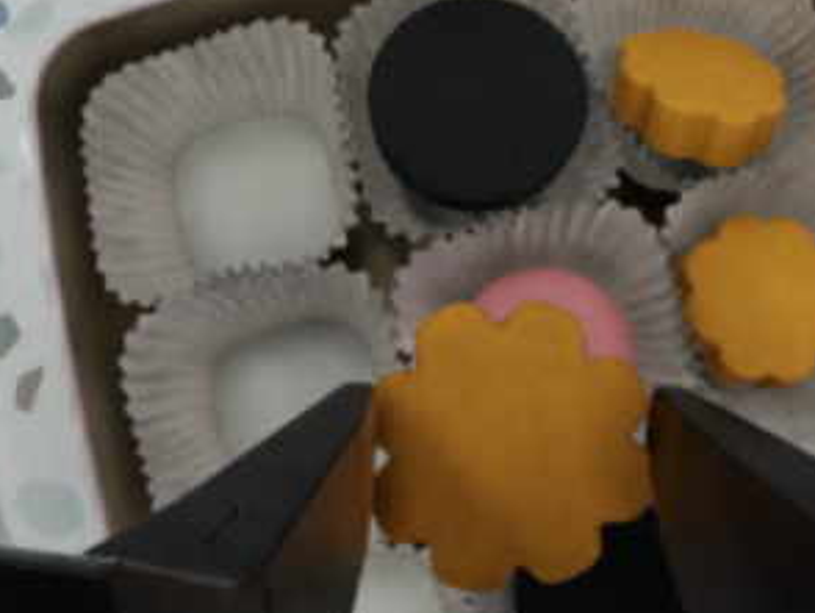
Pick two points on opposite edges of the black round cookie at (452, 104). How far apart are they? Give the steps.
Real span ~ 4.5 cm
Edges: (369, 104), (586, 104)
Span in the image = 586 - 369 = 217 px
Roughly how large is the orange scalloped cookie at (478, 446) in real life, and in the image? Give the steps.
Real span ~ 3.5 cm
Edges: (382, 450), (637, 442)
Span in the image = sqrt((637 - 382)**2 + (450 - 442)**2) = 255 px
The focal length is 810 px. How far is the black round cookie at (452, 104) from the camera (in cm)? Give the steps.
Distance from the camera = focal length * real span / span in the image = 810 * 4.5 / 217 = 16.8 cm
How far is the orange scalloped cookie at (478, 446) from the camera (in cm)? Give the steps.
Distance from the camera = focal length * real span / span in the image = 810 * 3.5 / 255 = 11.1 cm
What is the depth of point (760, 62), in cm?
18.2
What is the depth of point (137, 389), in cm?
16.2
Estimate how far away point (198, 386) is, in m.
0.186
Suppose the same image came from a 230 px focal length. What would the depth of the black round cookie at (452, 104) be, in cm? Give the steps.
Distance from the camera = focal length * real span / span in the image = 230 * 4.5 / 217 = 4.8 cm
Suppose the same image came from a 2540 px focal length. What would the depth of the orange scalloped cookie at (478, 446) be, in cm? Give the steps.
Distance from the camera = focal length * real span / span in the image = 2540 * 3.5 / 255 = 34.9 cm
